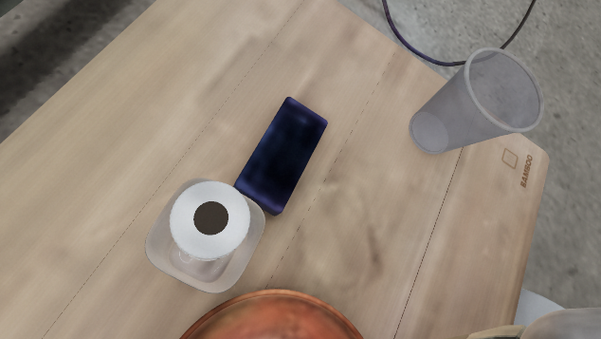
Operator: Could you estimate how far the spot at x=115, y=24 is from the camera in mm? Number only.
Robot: 857
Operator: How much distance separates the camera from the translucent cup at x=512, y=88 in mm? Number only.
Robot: 405
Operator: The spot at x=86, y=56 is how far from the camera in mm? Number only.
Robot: 808
